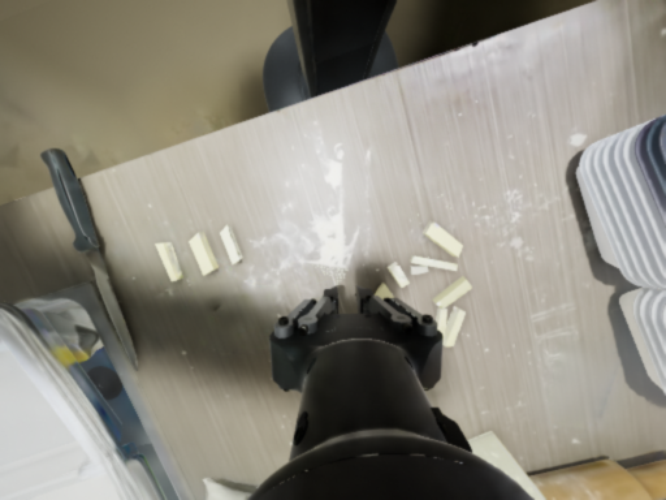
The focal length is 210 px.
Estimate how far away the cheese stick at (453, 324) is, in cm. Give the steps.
Physical span ≈ 5.0 cm
Edges: (446, 346), (459, 308)
Span in pixels = sqrt((459 - 446)^2 + (346 - 308)^2) = 40 px
Depth = focal length * physical span / span in pixels = 210 * 5.0 / 40 = 26.2 cm
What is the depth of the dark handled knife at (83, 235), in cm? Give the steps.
Physical span ≈ 25.5 cm
Edges: (52, 148), (126, 352)
Span in pixels = sqrt((126 - 52)^2 + (352 - 148)^2) = 217 px
Depth = focal length * physical span / span in pixels = 210 * 25.5 / 217 = 24.7 cm
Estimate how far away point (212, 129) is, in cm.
111.8
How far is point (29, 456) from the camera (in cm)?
28.7
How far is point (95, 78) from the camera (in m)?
1.09
